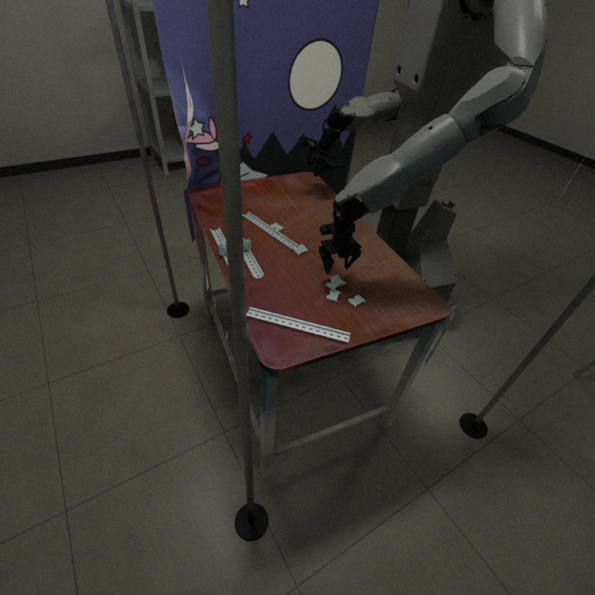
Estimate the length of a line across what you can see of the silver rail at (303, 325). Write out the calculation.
Actual size ≈ 29.3 cm
Edge pixels: (248, 311), (349, 338)
Apparent size = √((349 - 248)² + (338 - 311)²) = 105 px
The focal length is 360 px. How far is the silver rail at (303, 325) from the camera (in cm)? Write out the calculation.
Depth = focal length · actual size / apparent size = 360 · 29.3 / 105 = 100.5 cm
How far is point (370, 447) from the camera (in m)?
1.533
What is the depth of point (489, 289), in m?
2.350
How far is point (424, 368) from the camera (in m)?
1.853
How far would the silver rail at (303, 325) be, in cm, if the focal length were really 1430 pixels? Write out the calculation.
Depth = focal length · actual size / apparent size = 1430 · 29.3 / 105 = 399.0 cm
